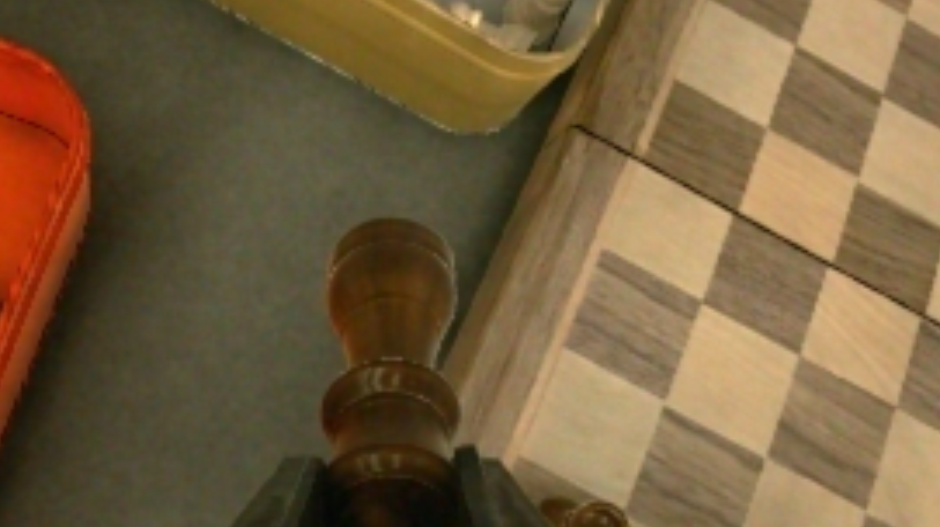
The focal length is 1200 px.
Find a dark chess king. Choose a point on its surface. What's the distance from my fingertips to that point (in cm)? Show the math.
Where the fingertips would meet: at (389, 444), depth ≈ 13.7 cm
Dark chess king: at (376, 282), depth ≈ 15.9 cm
Forward = object depth - fingertip depth = 15.9 - 13.7 = 2.2 cm
Right of the fingertips ≈ -0.2 cm
Down from the fingertips ≈ -1.5 cm
Distance = sqrt(forward^2 + right^2 + down^2) = sqrt(2.2^2 + (-0.2)^2 + (-1.5)^2) = 2.7 cm
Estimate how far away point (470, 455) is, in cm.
13.4
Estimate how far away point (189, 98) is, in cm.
33.6
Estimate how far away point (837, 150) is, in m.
0.35
